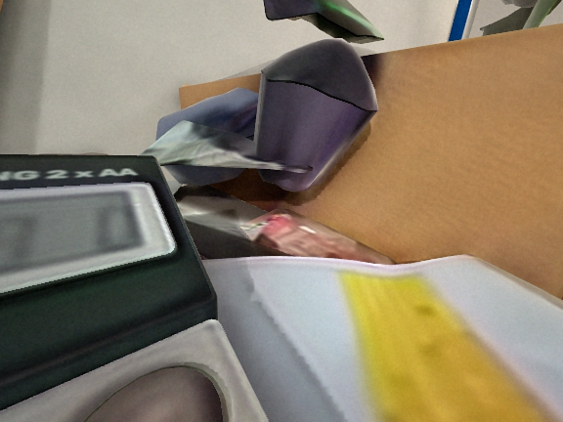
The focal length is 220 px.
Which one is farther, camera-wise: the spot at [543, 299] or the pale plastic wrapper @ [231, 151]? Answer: the pale plastic wrapper @ [231, 151]
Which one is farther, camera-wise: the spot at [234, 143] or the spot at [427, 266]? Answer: the spot at [234, 143]
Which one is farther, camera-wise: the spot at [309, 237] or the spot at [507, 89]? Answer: the spot at [309, 237]
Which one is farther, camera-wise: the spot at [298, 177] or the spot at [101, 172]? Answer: the spot at [298, 177]
